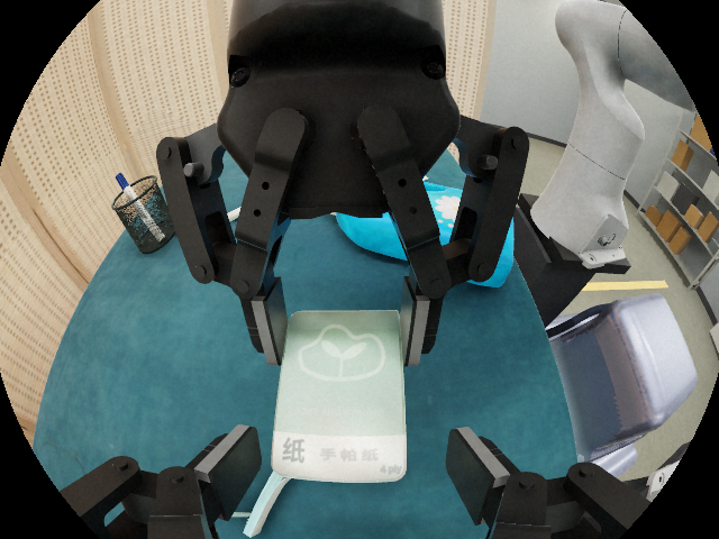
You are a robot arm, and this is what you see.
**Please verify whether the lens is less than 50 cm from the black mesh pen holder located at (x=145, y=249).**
Yes

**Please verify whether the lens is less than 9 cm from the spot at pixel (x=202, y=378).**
No

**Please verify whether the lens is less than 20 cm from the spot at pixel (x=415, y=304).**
Yes

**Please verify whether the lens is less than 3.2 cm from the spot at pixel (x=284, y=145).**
No

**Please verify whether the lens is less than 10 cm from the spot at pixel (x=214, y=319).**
No

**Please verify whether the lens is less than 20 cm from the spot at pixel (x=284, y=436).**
Yes

